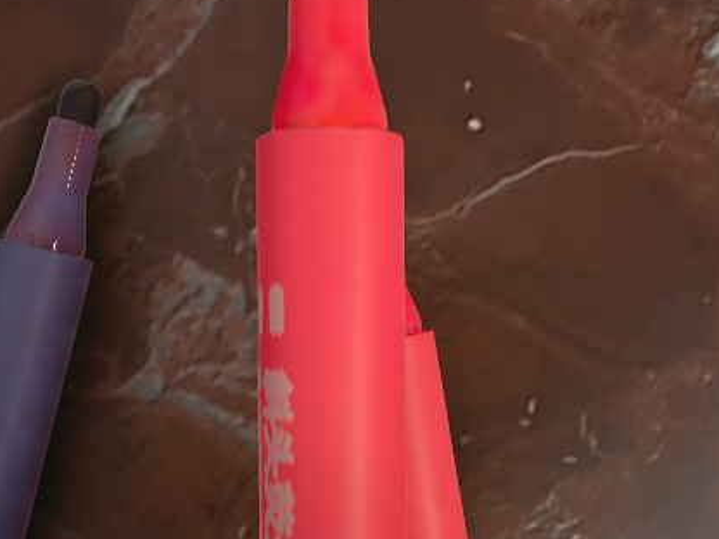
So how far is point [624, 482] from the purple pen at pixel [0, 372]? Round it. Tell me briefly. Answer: Roughly 10cm in a straight line.
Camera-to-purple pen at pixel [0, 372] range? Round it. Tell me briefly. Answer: Roughly 13cm from the viewpoint.
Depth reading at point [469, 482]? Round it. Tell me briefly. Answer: 15cm, roughly.
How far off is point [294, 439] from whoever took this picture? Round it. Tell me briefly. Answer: 9cm, roughly.
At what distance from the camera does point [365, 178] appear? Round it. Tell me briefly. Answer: 9cm from the camera.
